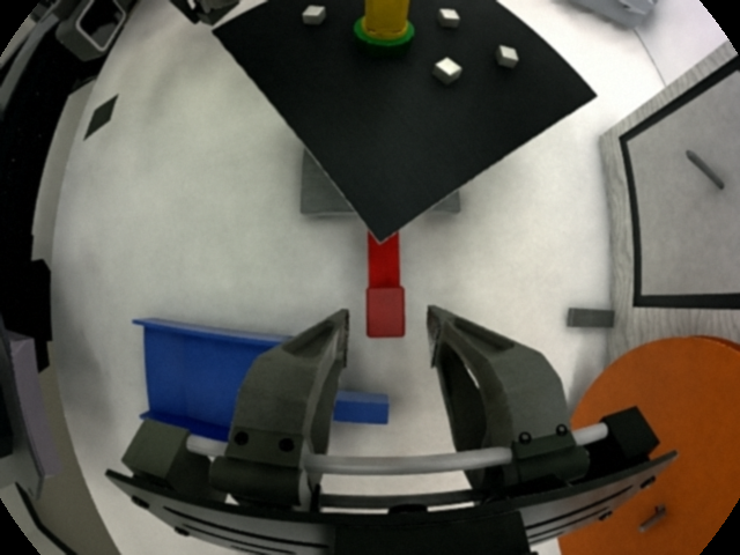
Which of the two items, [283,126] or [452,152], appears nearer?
[452,152]

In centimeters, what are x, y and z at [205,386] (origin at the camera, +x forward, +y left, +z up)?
(18.5, 12.1, -8.0)

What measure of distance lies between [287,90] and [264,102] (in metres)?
0.139

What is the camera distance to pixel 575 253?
0.624ft

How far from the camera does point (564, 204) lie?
192 mm

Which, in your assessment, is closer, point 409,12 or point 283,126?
point 409,12

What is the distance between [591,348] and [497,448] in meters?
0.192

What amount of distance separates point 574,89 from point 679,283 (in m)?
0.137

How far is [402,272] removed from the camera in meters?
0.191

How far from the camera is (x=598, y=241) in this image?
19.1 centimetres

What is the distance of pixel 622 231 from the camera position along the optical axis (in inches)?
6.83

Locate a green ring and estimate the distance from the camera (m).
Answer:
[362, 38], 0.088 m

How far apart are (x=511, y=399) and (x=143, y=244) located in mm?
265

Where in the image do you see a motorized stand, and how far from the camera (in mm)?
(386, 319), 133 mm

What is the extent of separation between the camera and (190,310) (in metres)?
0.192

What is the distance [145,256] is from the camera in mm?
194

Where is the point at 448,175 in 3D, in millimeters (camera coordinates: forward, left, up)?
(92, -26, 34)

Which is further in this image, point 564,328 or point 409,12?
point 564,328

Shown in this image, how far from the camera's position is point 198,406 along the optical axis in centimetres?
18.4
